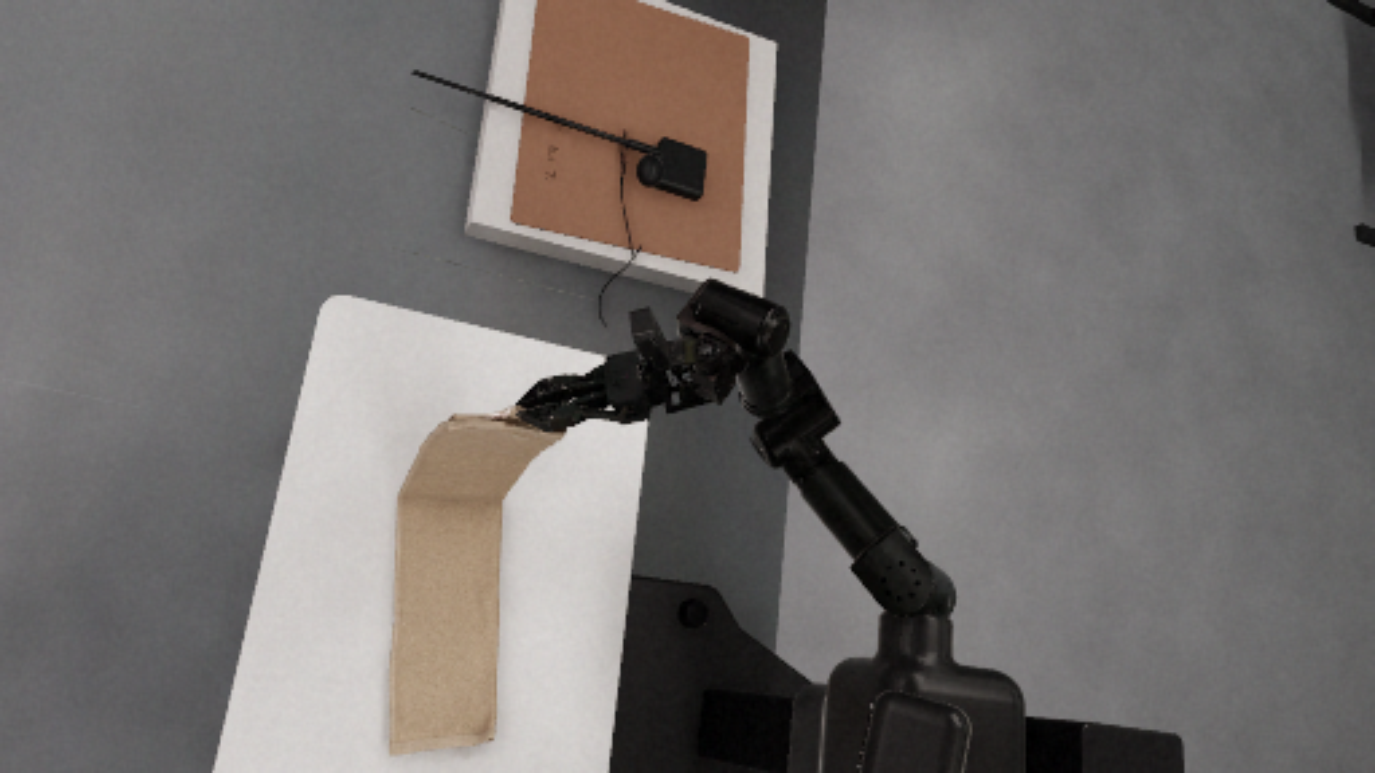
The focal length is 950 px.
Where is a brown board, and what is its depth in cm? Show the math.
Position in the image: (659, 63)
Endpoints: (521, 117), (746, 144)
Apparent size = sqrt((746 - 521)^2 + (144 - 117)^2) = 227 px
Actual size: about 68.7 cm
Distance = focal length * actual size / apparent size = 950 * 68.7 / 227 = 287.5 cm
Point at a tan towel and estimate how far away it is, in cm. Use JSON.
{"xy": [433, 538], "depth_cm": 155.6}
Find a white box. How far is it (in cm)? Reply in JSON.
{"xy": [688, 280], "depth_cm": 271.2}
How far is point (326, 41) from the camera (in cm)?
253.0
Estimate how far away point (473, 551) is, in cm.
157.5
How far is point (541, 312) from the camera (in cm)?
259.2
